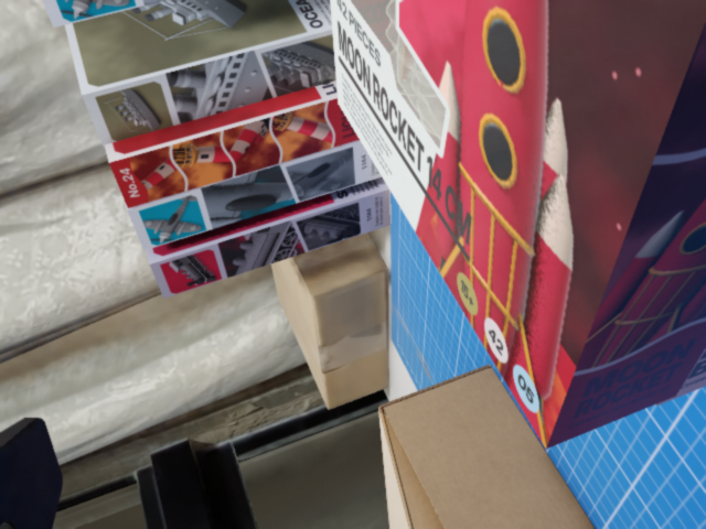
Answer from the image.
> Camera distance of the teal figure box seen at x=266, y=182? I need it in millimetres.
Around 494 millimetres.
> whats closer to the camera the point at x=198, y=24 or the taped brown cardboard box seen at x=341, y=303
The point at x=198, y=24.
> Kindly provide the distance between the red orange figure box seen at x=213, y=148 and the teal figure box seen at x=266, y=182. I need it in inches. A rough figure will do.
Around 2 inches.
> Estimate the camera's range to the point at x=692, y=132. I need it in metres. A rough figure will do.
Around 0.11 metres.
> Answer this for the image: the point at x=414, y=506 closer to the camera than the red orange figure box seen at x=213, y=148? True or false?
True.
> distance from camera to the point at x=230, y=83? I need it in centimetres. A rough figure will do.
Around 45 centimetres.
